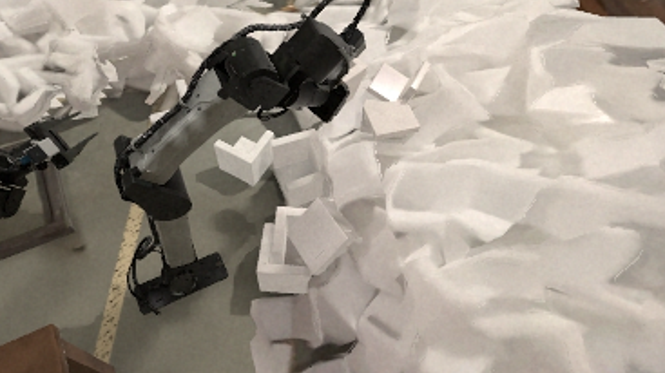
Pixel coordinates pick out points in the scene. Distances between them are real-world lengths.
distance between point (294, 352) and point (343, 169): 39.2cm
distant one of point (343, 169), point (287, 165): Point (287, 165)
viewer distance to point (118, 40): 127.5cm
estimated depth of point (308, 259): 89.9cm
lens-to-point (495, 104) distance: 92.4cm
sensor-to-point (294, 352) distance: 88.7cm
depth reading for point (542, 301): 67.4cm
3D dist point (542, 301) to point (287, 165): 71.1cm
